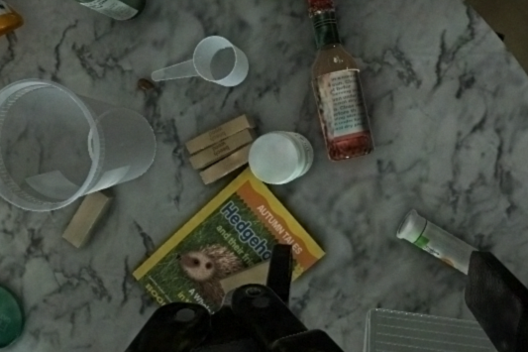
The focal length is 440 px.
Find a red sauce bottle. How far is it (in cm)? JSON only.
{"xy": [344, 70], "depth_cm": 43.3}
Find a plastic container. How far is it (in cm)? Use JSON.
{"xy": [87, 140], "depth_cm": 52.1}
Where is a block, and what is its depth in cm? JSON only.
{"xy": [225, 164], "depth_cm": 47.9}
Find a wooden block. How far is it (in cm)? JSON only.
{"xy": [82, 219], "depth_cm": 51.7}
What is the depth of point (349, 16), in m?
0.475
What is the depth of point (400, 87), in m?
0.473
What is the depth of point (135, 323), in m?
0.536
